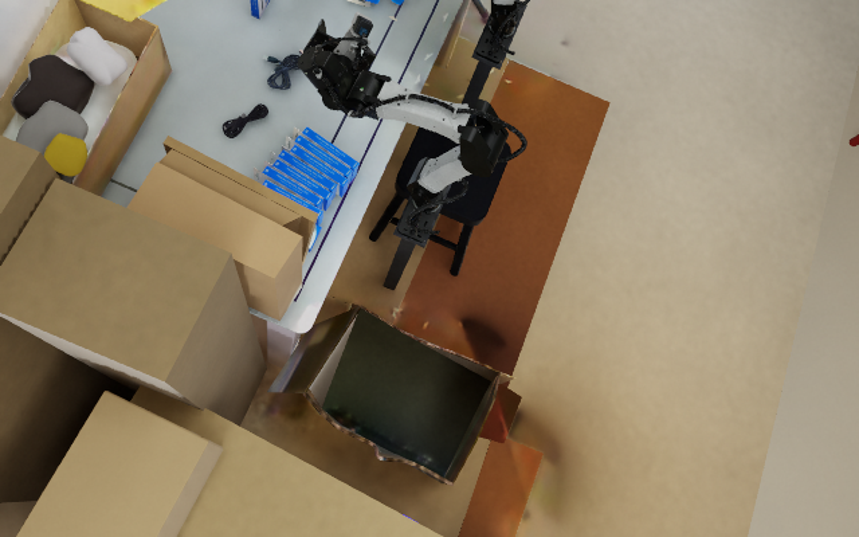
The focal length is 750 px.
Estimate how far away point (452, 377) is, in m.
2.453
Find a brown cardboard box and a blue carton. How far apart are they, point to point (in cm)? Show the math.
Brown cardboard box: at (179, 157), depth: about 137.5 cm
Blue carton: at (345, 172), depth: about 173.0 cm
Gap in the image plane: about 26.6 cm
Depth gap = 173.0 - 137.5 = 35.5 cm
Straight-line distance = sqrt(gap in the image plane^2 + depth gap^2) = sqrt(26.6^2 + 35.5^2) = 44.4 cm
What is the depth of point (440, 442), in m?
2.391
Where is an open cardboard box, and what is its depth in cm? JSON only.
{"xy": [372, 381], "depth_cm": 241.0}
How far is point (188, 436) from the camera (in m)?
1.294
